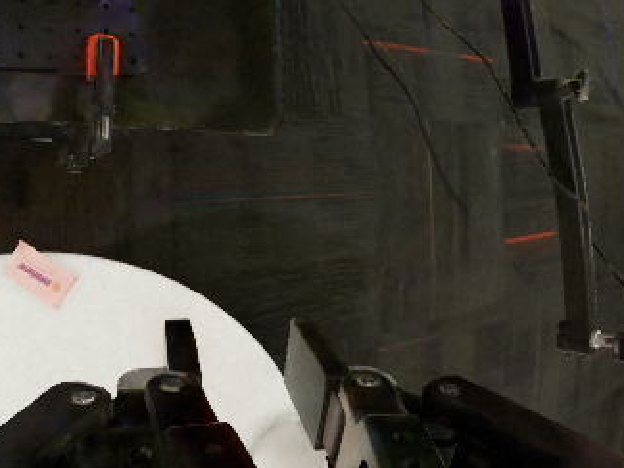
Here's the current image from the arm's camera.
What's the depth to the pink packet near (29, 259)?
46.8 cm

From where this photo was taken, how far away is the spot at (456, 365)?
191.9 cm

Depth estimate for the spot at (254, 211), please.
145.2 cm

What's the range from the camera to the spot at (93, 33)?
47.4 cm

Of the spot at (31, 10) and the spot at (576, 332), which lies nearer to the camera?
The spot at (31, 10)

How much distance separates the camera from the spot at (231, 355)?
58.9 cm

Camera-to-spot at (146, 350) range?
53.7 cm

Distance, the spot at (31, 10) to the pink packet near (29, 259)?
22.0 cm

